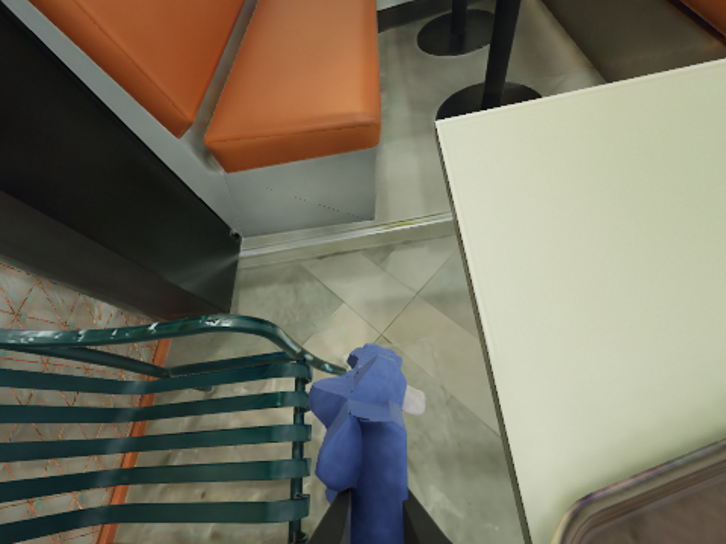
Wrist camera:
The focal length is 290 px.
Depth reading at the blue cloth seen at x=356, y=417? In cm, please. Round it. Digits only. 9
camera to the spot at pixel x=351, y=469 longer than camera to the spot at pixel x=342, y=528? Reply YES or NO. YES
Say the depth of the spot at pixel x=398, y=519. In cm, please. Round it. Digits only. 9
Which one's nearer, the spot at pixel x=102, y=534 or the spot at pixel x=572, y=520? spot at pixel x=572, y=520
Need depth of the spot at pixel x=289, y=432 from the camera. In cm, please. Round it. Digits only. 58
